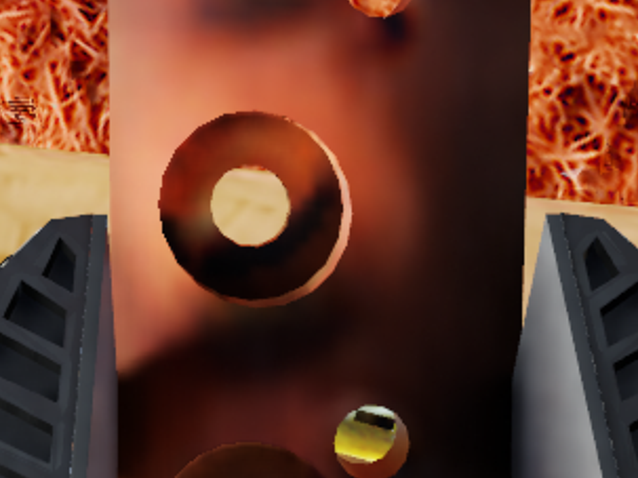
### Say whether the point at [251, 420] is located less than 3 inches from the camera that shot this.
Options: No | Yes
No

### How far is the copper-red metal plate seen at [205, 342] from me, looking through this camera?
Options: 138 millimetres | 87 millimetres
138 millimetres

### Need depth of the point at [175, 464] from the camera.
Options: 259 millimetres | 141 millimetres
141 millimetres

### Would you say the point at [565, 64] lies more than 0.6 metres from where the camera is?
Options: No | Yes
Yes

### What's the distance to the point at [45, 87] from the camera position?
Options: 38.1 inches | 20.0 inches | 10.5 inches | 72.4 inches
38.1 inches

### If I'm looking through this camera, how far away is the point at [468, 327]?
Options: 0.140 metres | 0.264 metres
0.140 metres

